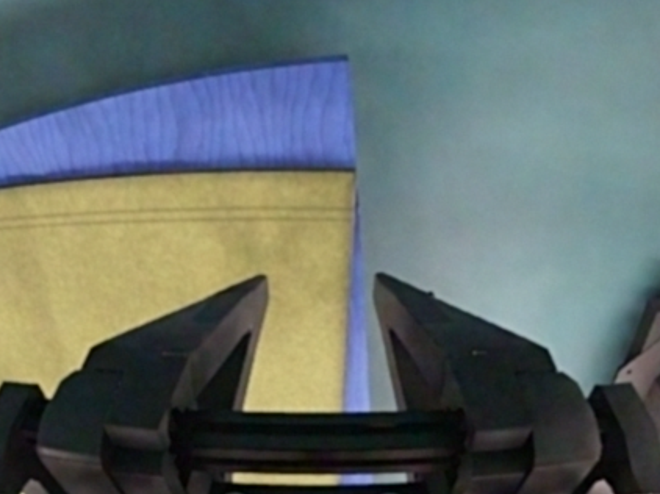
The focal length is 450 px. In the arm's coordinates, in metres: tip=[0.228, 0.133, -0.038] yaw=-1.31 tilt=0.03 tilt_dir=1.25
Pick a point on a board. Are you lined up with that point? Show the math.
Board: pixel (204, 110)
Going straight down, the gripper lands at: (321, 266)
Error right in the image ≈ -0.040 m
Error up in the image ≈ 0.058 m
Image right, in the arm's axes = (cos(yaw), sin(yaw)) = (cos(-1.31), sin(-1.31)) = (0.258, -0.966)
Image up, in the arm's axes = (-sin(yaw), cos(yaw)) = (0.966, 0.258)
Move = error right * image right + error up * image up = -0.040 * (0.258, -0.966) + 0.058 * (0.966, 0.258) = (0.046, 0.054) m
New position = tip + move = (0.228, 0.133) + (0.046, 0.054) = (0.274, 0.187) m
Length of the move = sqrt(0.046^2 + 0.054^2) = 0.071 m
Lined up (within 0.02 m)? 0.071 >= 0.02, so no
